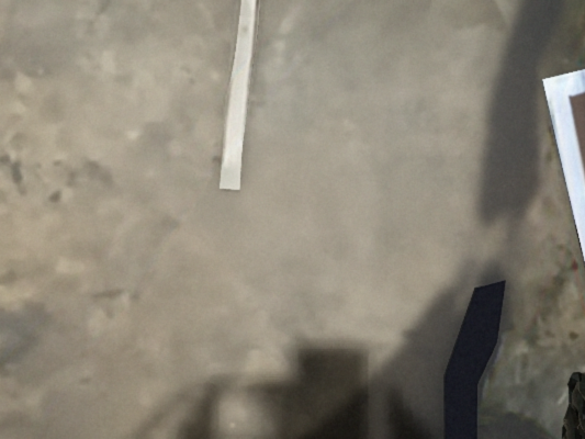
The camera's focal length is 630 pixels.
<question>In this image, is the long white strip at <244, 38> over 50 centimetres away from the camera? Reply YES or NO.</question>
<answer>NO</answer>
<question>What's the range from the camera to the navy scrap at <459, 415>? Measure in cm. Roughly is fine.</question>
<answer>38 centimetres</answer>
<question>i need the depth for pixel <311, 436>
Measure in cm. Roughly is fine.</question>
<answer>38 centimetres</answer>
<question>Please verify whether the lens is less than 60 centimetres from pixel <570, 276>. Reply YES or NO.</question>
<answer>YES</answer>
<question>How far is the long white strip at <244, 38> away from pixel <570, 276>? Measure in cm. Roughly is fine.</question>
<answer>24 centimetres</answer>
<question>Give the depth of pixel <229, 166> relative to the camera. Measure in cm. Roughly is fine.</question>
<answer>37 centimetres</answer>
